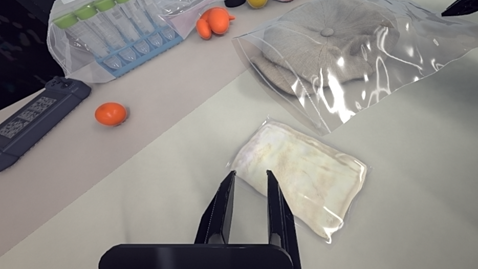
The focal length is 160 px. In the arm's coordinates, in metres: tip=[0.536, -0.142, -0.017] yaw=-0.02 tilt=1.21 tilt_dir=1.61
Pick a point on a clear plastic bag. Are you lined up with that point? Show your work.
Clear plastic bag: at (372, 51)
Where the gripper would land if it went straight down: (261, 187)
Error right in the picture ≈ 0.171 m
Error up in the picture ≈ 0.186 m
Picture right, in the arm's axes = (cos(yaw), sin(yaw)) = (cos(-0.02), sin(-0.02)) = (1.000, -0.020)
Picture up, in the arm's axes = (-sin(yaw), cos(yaw)) = (0.020, 1.000)
Move = error right * picture right + error up * picture up = 0.171 * (1.000, -0.020) + 0.186 * (0.020, 1.000) = (0.175, 0.183) m
Goal = tip + move = (0.536, -0.142) + (0.175, 0.183) = (0.711, 0.041) m
Distance to move = sqrt(0.175^2 + 0.183^2) = 0.253 m
Lined up (within 0.02 m)? 0.253 >= 0.02, so no
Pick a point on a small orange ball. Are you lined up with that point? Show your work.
Small orange ball: at (102, 114)
Where the gripper would land if it went straight down: (261, 187)
Error right in the picture ≈ -0.268 m
Error up in the picture ≈ 0.122 m
Picture right, in the arm's axes = (cos(yaw), sin(yaw)) = (cos(-0.02), sin(-0.02)) = (1.000, -0.020)
Picture up, in the arm's axes = (-sin(yaw), cos(yaw)) = (0.020, 1.000)
Move = error right * picture right + error up * picture up = -0.268 * (1.000, -0.020) + 0.122 * (0.020, 1.000) = (-0.266, 0.127) m
Goal = tip + move = (0.536, -0.142) + (-0.266, 0.127) = (0.270, -0.015) m
Distance to move = sqrt((-0.266)^2 + 0.127^2) = 0.295 m
Lined up (within 0.02 m)? 0.295 >= 0.02, so no
